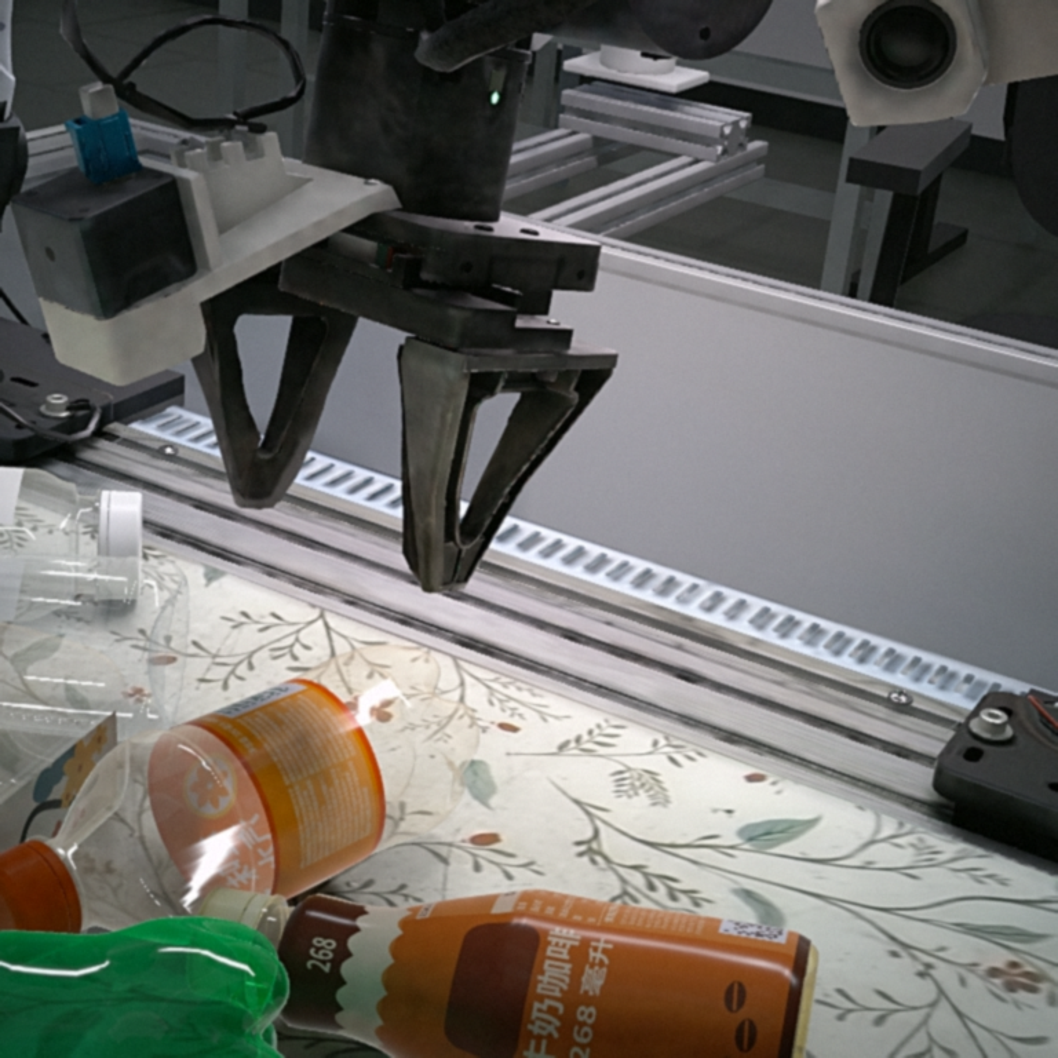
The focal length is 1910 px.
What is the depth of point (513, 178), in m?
1.452
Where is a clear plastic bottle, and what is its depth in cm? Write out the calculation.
Location: (215, 802)
Endpoints: (223, 708), (295, 895)
Apparent size = √((295 - 223)² + (895 - 708)²) = 200 px
Physical size ≈ 5.7 cm
Distance = focal length × physical size / apparent size = 1910 × 5.7 / 200 = 54.4 cm
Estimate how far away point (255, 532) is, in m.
0.803
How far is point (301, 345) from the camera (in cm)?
59.3
